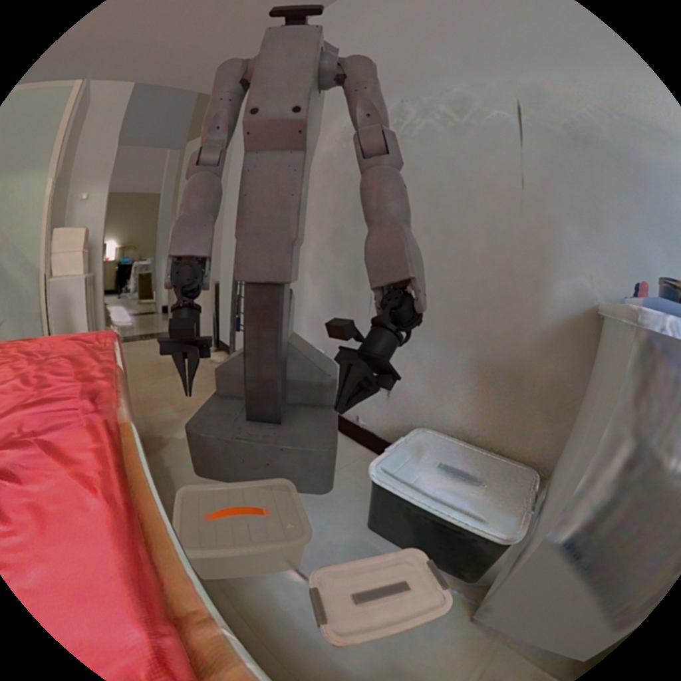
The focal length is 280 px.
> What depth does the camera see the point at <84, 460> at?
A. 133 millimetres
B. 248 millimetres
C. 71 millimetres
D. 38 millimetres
B. 248 millimetres
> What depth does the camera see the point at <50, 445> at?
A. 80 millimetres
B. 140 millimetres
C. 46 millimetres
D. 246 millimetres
D. 246 millimetres
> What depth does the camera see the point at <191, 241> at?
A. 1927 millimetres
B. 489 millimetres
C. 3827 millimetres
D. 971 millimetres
B. 489 millimetres
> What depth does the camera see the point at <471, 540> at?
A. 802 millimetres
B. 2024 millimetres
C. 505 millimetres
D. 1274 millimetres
C. 505 millimetres
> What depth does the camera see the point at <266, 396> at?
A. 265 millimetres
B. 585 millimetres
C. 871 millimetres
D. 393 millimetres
C. 871 millimetres
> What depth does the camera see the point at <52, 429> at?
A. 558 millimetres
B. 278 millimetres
B. 278 millimetres
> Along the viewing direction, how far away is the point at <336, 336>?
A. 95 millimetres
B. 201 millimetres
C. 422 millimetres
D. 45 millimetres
C. 422 millimetres
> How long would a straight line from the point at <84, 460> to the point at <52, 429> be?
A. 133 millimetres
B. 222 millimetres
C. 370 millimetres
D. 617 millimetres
A. 133 millimetres
